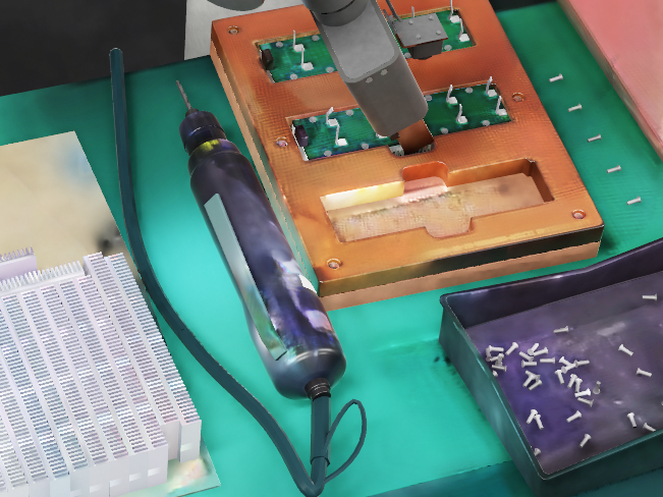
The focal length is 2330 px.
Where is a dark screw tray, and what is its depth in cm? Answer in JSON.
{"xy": [619, 310], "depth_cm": 173.1}
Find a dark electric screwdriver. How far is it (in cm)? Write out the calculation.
Location: (235, 231)
Opposite edges: (218, 254), (280, 227)
Size in the image = √((280 − 218)² + (254 − 227)²) = 68 px
True size ≈ 5.0 cm
Distance = focal length × true size ÷ size in the image = 2330 × 5.0 ÷ 68 = 171.3 cm
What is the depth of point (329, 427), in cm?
162.3
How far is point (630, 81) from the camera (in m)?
1.858
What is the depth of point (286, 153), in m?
1.776
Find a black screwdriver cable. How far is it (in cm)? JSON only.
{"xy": [321, 405], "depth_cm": 163.2}
